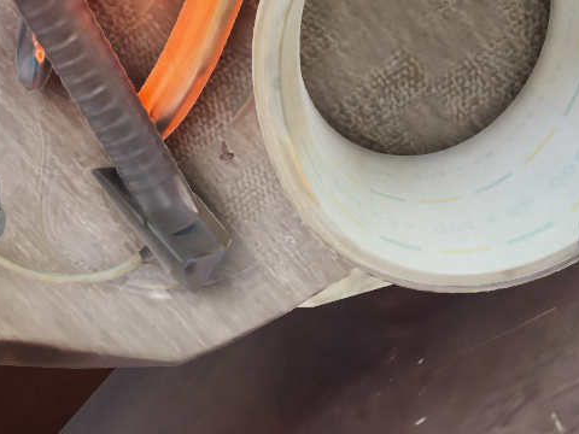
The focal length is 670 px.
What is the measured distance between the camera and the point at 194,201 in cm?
20.0

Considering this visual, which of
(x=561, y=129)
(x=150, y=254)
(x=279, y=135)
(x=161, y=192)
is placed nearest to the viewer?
(x=279, y=135)

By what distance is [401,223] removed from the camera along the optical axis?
0.164m

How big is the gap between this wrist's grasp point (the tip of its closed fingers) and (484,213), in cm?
7.9

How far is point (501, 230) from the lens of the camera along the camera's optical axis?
15.7cm

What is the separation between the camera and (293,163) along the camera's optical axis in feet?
0.452

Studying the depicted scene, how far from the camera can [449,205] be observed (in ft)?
0.573

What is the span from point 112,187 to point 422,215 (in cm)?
9.1

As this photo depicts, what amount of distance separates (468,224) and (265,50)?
0.069 m

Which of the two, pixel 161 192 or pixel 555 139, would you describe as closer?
pixel 555 139

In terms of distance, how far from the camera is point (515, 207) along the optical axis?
0.161 metres

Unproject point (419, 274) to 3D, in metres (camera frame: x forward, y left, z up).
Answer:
(0.144, -0.028, -0.012)

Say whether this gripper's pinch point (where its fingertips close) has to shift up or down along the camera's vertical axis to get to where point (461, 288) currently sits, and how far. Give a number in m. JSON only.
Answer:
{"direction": "down", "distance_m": 0.028}

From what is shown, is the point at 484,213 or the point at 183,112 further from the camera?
the point at 183,112

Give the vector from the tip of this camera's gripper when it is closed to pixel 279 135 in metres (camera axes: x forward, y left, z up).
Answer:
(0.032, 0.003, 0.004)

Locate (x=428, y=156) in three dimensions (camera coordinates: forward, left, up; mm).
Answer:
(208, -43, 19)

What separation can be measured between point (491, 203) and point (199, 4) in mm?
94

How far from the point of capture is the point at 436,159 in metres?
0.204

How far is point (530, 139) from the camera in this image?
0.570ft

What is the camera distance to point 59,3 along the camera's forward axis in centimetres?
17.0

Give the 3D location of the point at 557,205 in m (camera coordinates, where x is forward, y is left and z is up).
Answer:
(0.151, -0.060, 0.003)

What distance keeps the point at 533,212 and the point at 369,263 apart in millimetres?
42

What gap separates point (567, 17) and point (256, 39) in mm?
93

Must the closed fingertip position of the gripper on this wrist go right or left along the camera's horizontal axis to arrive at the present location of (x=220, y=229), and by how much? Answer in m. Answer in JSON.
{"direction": "left", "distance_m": 0.022}

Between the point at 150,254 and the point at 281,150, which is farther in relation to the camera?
the point at 150,254

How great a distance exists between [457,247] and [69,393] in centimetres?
116.9

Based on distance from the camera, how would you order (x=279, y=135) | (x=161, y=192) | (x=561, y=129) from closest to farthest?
(x=279, y=135), (x=561, y=129), (x=161, y=192)
